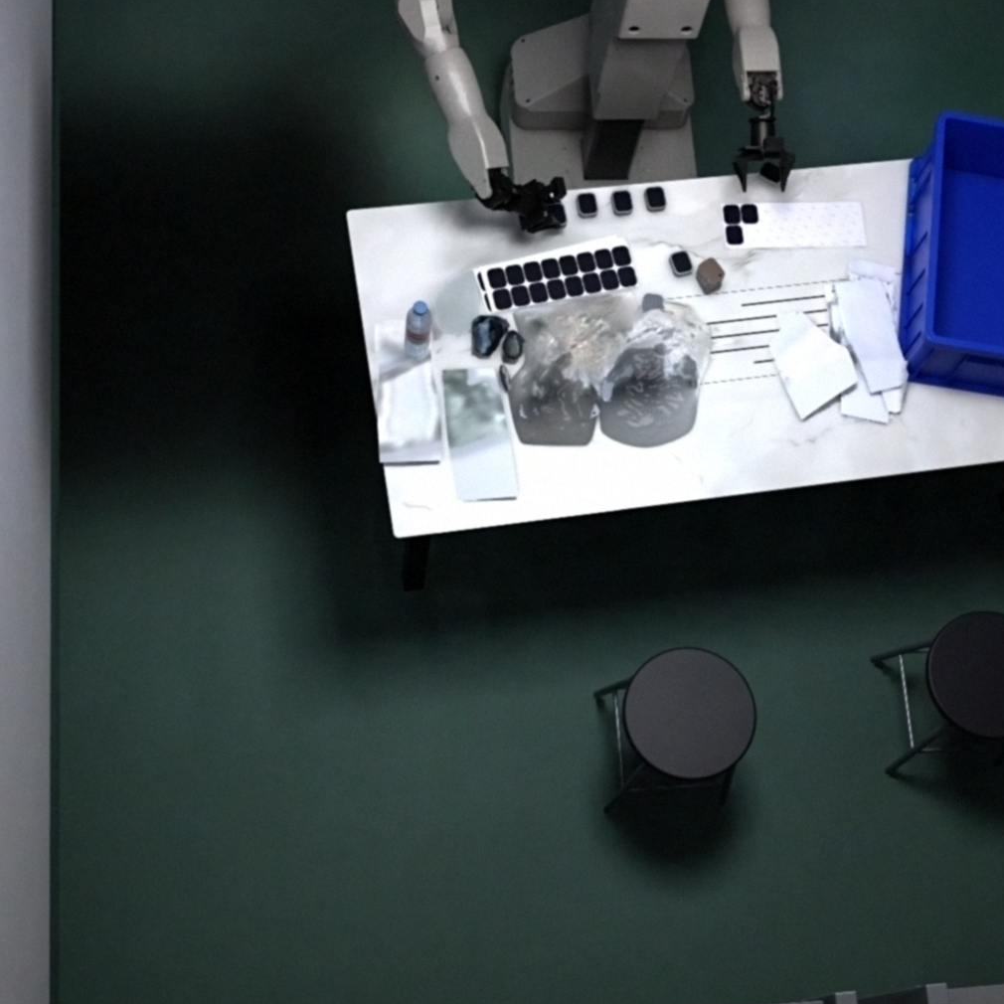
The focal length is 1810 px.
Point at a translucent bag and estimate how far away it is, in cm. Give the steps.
Location: (556, 390)
Opposite edges: (567, 445), (576, 299)
Span in the image = sqrt((576 - 567)^2 + (445 - 299)^2) = 146 px
Real span ≈ 35.2 cm
Distance = focal length * real span / span in the image = 1810 * 35.2 / 146 = 436.4 cm
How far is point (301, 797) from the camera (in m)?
4.506
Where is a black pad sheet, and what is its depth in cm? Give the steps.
Location: (539, 271)
Opposite edges: (486, 289), (632, 263)
Span in the image = sqrt((632 - 486)^2 + (289 - 263)^2) = 148 px
Real span ≈ 35.1 cm
Distance = focal length * real span / span in the image = 1810 * 35.1 / 148 = 429.3 cm
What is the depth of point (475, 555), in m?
4.763
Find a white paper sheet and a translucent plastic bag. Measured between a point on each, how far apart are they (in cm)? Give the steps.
White paper sheet: at (797, 346), depth ≈ 424.9 cm
Translucent plastic bag: at (644, 399), depth ≈ 413.6 cm
Difference across the image ≈ 38.2 cm
Depth difference = 424.9 - 413.6 = 11.3 cm
Total distance = sqrt(difference across the image^2 + depth difference^2) = sqrt(38.2^2 + 11.3^2) = 39.8 cm
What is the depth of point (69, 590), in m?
4.574
